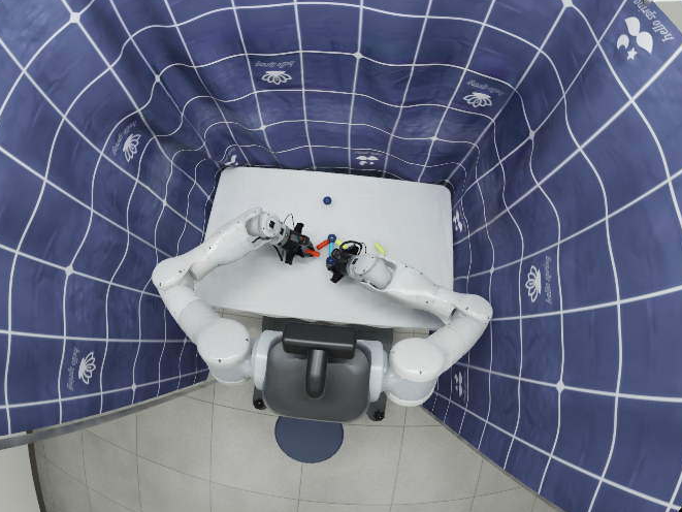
I'd like the distance from the camera to the surface at x=304, y=219. Give it in m. Use a full sentence.
From the lens, the surface at x=304, y=219 is about 1.166 metres away.

Along the camera's depth axis, how much farther is the surface at x=268, y=493 than the surface at x=252, y=304 (m)? Use a full sentence.
The depth gap between the surface at x=252, y=304 and the farther surface at x=268, y=493 is 0.417 metres.

Tell which is farther away: the surface at x=461, y=354 or the surface at x=440, y=274. Use a full sentence.
In terms of distance to the camera, between the surface at x=461, y=354 and the surface at x=440, y=274 the larger belongs to the surface at x=440, y=274.

How far does the camera sit from the surface at x=348, y=376 (m)? Use a full sentence.
Measured from the camera, the surface at x=348, y=376 is 0.522 metres away.

0.6 metres: is the surface at x=270, y=187 farther than that from the camera? Return a boolean.
true

What's the spatial distance between the surface at x=270, y=187 and the surface at x=268, y=493 (m)? Use a full sentence.
Measured in 3D, the distance from the surface at x=270, y=187 to the surface at x=268, y=493 is 1.865 metres.

